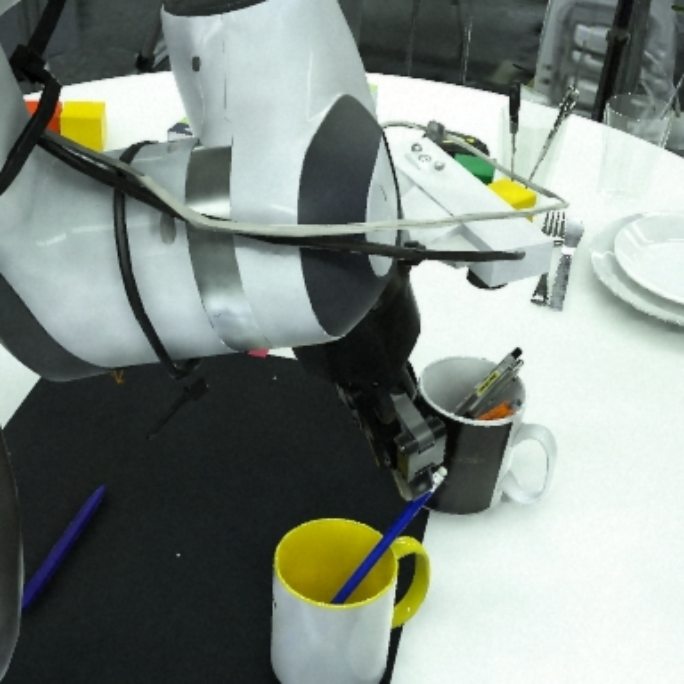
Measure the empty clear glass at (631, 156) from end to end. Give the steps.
Physical size ≈ 13.7 cm
Edge pixels: (622, 209), (642, 94)
Size in pixels = sqrt((642 - 622)^2 + (209 - 94)^2) = 117 px
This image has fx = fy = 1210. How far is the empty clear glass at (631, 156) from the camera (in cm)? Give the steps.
Depth = focal length * physical size / size in pixels = 1210 * 13.7 / 117 = 141.7 cm
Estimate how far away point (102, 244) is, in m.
0.49
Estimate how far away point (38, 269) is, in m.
0.49
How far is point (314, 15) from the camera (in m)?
0.52
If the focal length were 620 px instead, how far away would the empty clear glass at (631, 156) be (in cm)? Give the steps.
Depth = focal length * physical size / size in pixels = 620 * 13.7 / 117 = 72.6 cm
